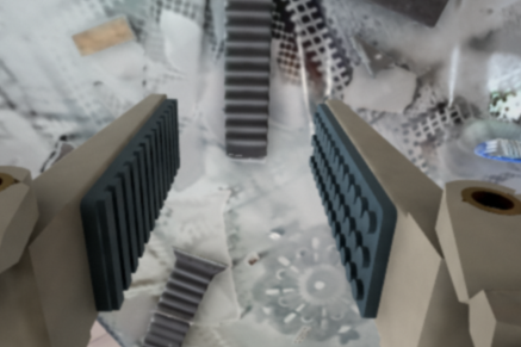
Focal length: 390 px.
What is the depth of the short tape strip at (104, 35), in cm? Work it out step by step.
Physical size ≈ 2.9 cm
Edge pixels: (76, 46), (128, 27)
Size in the image = √((128 - 76)² + (46 - 27)²) = 55 px
Depth = focal length · physical size / size in the image = 390 · 2.9 / 55 = 20.6 cm
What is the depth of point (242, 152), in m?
0.208
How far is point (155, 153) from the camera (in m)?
0.077
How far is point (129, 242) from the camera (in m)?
0.063
